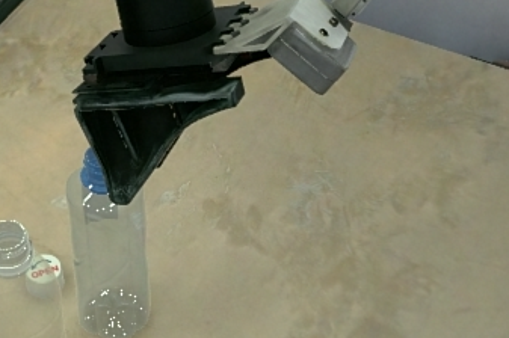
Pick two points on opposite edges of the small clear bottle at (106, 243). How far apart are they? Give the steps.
Physical size ≈ 5.4 cm
Endpoints: (71, 247), (146, 239)
Size in pixels = √((146 − 71)² + (247 − 239)²) = 75 px
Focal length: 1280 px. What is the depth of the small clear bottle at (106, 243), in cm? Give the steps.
Distance from the camera = focal length × physical size / size in pixels = 1280 × 5.4 / 75 = 92.2 cm
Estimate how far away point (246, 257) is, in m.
1.037
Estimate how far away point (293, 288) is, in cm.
101.0
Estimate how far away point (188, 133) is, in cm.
114.8
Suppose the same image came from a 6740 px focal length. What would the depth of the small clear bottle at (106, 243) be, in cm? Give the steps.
Distance from the camera = focal length × physical size / size in pixels = 6740 × 5.4 / 75 = 485.3 cm
